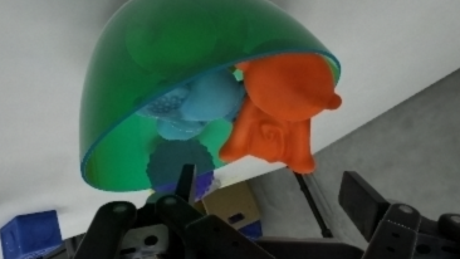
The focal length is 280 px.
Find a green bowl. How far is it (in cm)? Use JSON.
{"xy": [127, 71], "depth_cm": 10.3}
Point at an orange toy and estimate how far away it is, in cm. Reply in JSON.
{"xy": [303, 76], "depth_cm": 13.6}
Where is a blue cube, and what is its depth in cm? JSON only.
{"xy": [15, 240], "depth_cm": 37.6}
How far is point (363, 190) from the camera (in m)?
0.138
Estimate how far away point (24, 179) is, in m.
0.293
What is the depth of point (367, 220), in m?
0.134
